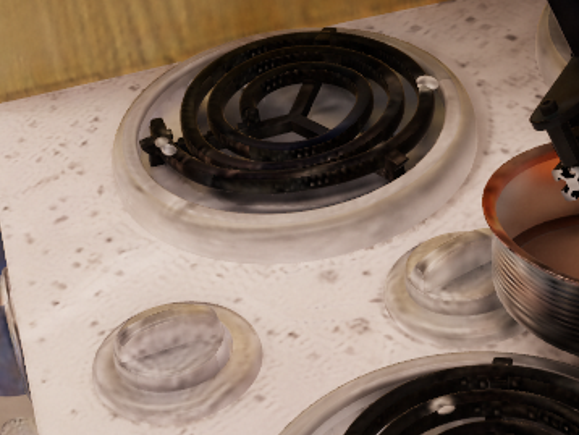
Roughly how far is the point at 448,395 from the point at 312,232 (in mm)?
101

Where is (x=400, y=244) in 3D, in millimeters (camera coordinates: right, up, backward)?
(37, -9, -593)

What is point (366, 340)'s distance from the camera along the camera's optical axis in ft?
1.829

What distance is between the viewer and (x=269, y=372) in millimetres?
551

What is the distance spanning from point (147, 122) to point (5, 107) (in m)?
0.069

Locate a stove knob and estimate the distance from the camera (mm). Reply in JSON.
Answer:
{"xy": [186, 348], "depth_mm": 547}

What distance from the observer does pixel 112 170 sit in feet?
2.127

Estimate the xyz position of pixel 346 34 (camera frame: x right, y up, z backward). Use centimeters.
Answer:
(2.2, 7.0, -66.9)

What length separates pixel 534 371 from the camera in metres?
0.510

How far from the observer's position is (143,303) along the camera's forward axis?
0.585 meters

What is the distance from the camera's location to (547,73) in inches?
25.75

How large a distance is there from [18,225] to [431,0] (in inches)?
7.81

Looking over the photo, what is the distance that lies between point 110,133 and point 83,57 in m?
0.041

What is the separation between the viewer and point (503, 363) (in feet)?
1.694

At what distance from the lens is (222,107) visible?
642mm
